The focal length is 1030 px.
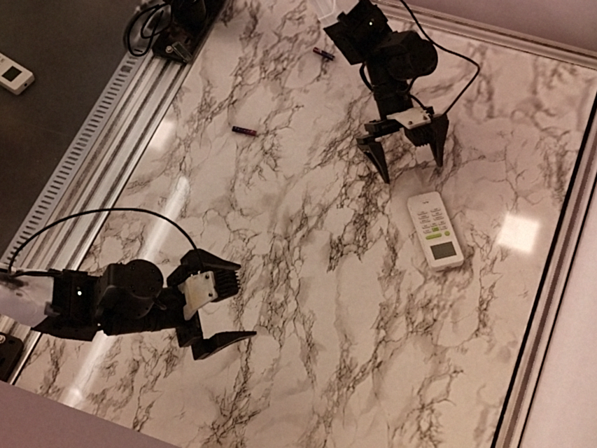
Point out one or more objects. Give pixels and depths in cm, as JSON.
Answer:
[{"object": "white remote control", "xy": [426, 206], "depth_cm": 169.6}]

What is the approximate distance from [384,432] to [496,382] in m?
0.19

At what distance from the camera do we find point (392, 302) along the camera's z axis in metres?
1.62

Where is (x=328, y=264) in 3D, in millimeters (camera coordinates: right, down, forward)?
(48, 66, 1665)

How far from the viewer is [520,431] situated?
151.8 cm

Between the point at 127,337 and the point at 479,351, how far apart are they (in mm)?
543

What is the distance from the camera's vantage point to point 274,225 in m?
1.71

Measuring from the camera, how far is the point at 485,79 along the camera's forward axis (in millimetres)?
1853

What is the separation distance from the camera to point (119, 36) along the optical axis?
1942 millimetres

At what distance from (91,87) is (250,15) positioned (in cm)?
33.1

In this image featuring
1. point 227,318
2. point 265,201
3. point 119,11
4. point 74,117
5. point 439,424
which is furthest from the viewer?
point 119,11

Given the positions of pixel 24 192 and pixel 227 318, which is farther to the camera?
pixel 24 192

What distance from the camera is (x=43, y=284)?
4.272 feet

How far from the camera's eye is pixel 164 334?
1611 millimetres

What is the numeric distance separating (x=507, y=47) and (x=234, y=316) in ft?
2.49

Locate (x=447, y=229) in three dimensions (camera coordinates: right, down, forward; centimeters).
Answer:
(24.0, 1.0, 167.2)

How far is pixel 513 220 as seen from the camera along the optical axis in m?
1.70

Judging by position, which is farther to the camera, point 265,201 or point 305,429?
point 265,201
